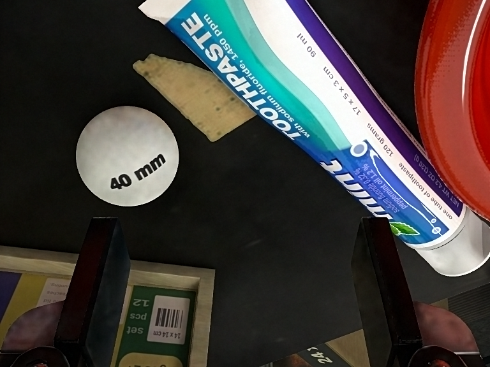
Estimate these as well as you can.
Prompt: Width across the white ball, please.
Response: Close to 38 millimetres.

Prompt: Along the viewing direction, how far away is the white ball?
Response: I'd estimate 182 millimetres.

